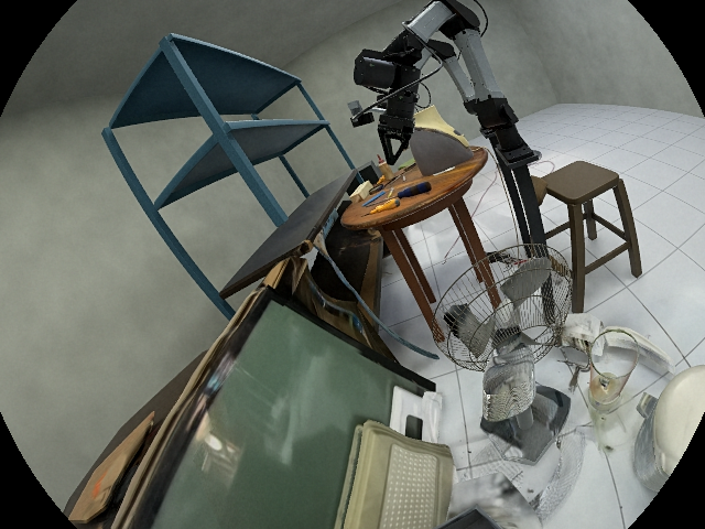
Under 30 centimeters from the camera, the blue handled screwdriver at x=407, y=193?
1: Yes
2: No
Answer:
2
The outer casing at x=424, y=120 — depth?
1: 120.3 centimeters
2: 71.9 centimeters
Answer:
2
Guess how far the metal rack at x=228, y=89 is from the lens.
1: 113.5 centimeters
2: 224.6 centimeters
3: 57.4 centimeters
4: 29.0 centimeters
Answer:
1
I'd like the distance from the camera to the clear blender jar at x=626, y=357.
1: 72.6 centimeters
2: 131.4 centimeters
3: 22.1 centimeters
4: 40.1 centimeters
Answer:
4
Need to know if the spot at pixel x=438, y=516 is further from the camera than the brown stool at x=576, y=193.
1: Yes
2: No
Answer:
2
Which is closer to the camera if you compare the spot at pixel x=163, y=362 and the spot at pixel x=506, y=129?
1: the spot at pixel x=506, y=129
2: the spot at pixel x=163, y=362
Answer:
1
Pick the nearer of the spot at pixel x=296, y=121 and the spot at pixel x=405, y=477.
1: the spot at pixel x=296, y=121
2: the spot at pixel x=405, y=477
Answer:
2
